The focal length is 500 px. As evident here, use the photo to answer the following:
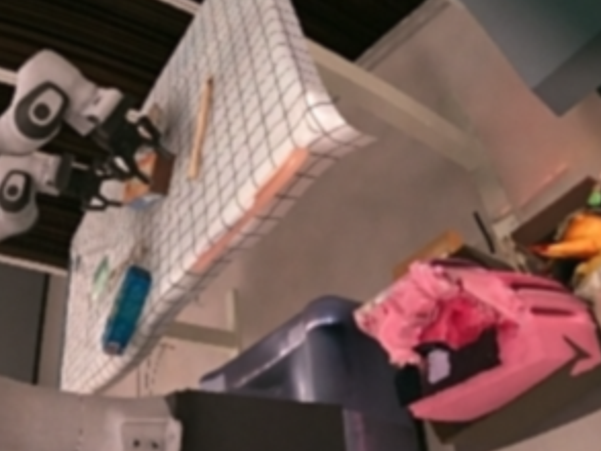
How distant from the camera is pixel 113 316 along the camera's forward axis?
0.968 metres

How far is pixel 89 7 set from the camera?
1.380 metres

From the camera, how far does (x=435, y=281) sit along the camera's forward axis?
89.5 centimetres

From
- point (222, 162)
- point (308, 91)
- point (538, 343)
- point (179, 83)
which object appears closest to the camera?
point (308, 91)

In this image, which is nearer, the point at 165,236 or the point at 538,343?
the point at 538,343

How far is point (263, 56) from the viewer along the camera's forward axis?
0.818m

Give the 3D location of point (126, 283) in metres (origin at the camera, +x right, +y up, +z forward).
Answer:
(-0.347, -0.116, 0.958)

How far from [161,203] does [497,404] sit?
2.601ft

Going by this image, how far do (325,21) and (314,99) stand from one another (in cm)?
99.9

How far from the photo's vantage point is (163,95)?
1.273 meters

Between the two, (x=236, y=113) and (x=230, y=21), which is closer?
(x=236, y=113)

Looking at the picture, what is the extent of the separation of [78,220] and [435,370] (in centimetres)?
173.4

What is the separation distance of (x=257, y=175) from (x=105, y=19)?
1.061 metres

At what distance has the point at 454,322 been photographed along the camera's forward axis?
0.851m

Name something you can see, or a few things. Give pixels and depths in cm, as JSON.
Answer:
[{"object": "table", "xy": [277, 97], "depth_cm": 74.0}, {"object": "blue cookie box", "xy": [115, 347], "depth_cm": 99.6}]

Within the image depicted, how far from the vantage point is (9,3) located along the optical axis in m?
1.283

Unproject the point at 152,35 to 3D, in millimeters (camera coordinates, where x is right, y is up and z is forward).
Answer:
(-457, 628, 1515)

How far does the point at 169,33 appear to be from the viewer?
1.522 meters
